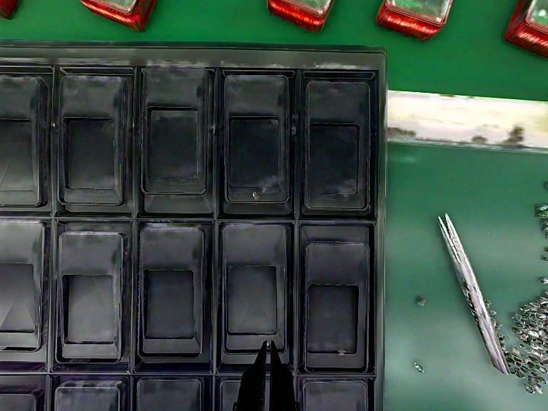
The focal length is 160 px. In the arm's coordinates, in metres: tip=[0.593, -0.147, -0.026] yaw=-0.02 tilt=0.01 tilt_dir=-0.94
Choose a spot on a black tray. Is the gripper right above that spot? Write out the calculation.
Black tray: pixel (173, 212)
Where the gripper would land: (269, 329)
Offset right in the picture ≈ -0.085 m
Offset up in the picture ≈ 0.104 m
Picture right, in the arm's axes = (cos(yaw), sin(yaw)) = (cos(-0.02), sin(-0.02)) = (1.000, -0.020)
Picture up, in the arm's axes = (-sin(yaw), cos(yaw)) = (0.020, 1.000)
Move = offset right × picture right + offset up × picture up = -0.085 × (1.000, -0.020) + 0.104 × (0.020, 1.000) = (-0.083, 0.106) m
Goal = tip + move = (0.593, -0.147) + (-0.083, 0.106) = (0.510, -0.041) m
Length of the move = √((-0.083)² + 0.106²) = 0.135 m
Lined up (within 0.02 m)? 0.135 ≥ 0.02, so no
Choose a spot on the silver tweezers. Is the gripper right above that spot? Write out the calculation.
Silver tweezers: pixel (468, 289)
Where the gripper would land: (269, 329)
Offset right in the picture ≈ 0.172 m
Offset up in the picture ≈ 0.037 m
Picture right, in the arm's axes = (cos(yaw), sin(yaw)) = (cos(-0.02), sin(-0.02)) = (1.000, -0.020)
Picture up, in the arm's axes = (-sin(yaw), cos(yaw)) = (0.020, 1.000)
Move = offset right × picture right + offset up × picture up = 0.172 × (1.000, -0.020) + 0.037 × (0.020, 1.000) = (0.173, 0.034) m
Goal = tip + move = (0.593, -0.147) + (0.173, 0.034) = (0.766, -0.113) m
Length of the move = √(0.173² + 0.034²) = 0.176 m
Lined up (within 0.02 m)? 0.176 ≥ 0.02, so no
